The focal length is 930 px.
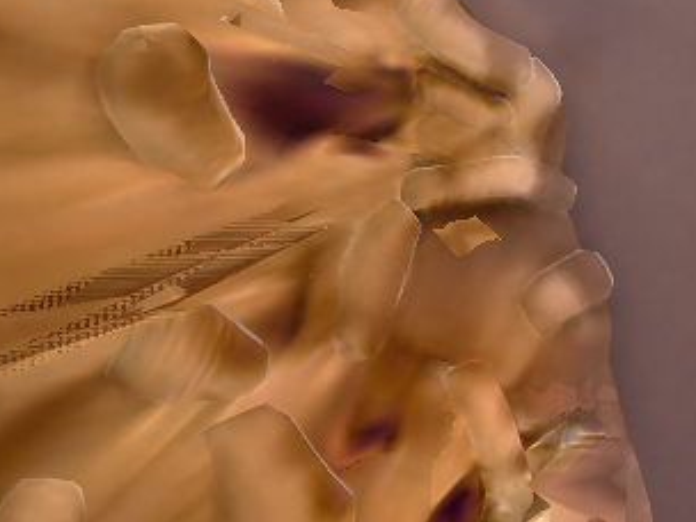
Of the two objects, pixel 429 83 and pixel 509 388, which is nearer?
pixel 509 388

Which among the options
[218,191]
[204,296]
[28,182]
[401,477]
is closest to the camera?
[28,182]

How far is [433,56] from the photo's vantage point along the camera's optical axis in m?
0.276

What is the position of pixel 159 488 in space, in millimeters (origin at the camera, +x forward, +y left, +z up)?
(137, 26, -32)

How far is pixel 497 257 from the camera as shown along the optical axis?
0.253 meters

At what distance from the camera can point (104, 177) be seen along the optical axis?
0.112 m

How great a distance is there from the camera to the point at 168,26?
4.44 inches

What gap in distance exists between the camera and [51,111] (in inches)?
4.18

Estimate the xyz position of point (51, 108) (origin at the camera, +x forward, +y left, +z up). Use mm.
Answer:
(106, 31, 16)

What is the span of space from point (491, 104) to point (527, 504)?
119 mm

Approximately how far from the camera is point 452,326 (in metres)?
0.217

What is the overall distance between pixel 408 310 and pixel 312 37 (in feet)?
0.215

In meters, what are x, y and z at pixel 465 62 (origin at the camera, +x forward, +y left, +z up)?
(0.276, -0.035, 0.059)

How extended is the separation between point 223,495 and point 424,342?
0.072 meters

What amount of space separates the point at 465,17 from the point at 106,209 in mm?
195

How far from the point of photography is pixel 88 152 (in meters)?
0.113

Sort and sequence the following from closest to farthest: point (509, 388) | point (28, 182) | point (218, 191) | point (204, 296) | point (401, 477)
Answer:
point (28, 182) → point (218, 191) → point (204, 296) → point (401, 477) → point (509, 388)

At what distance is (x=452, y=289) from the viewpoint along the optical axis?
0.234 metres

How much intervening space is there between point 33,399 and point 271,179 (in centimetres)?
4.9

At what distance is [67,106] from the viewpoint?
10.9 centimetres

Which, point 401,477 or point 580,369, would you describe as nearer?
point 401,477
